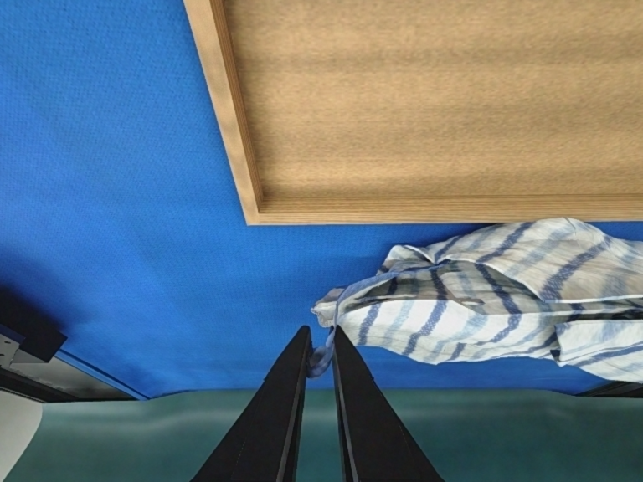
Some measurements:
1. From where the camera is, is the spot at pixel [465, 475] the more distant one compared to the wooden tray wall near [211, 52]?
yep
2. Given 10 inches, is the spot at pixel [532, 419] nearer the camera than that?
nope
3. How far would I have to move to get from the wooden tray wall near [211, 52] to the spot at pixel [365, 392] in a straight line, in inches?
~5.0 inches
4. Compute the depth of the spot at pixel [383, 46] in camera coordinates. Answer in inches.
~3.7 inches
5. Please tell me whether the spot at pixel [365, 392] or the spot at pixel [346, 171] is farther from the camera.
the spot at pixel [346, 171]
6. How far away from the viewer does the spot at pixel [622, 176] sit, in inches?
~5.3 inches
